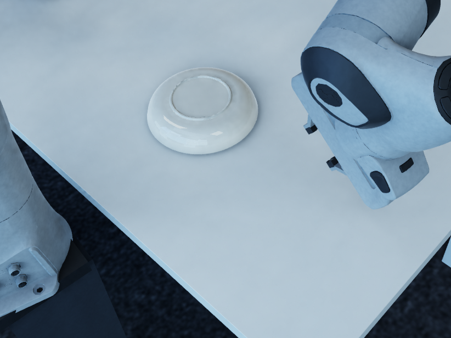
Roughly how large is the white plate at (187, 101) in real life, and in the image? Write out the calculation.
Real span ≈ 17.5 cm
Edges: (147, 110), (257, 110)
Apparent span = 257 - 147 = 110 px
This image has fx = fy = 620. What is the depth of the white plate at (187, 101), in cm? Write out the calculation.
Distance = focal length * real span / apparent span = 620 * 17.5 / 110 = 98.6 cm
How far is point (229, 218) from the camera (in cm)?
87.9
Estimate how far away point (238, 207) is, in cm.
89.1
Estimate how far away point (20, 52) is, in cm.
113.9
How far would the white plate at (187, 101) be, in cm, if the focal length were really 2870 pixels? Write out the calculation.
Distance = focal length * real span / apparent span = 2870 * 17.5 / 110 = 456.6 cm
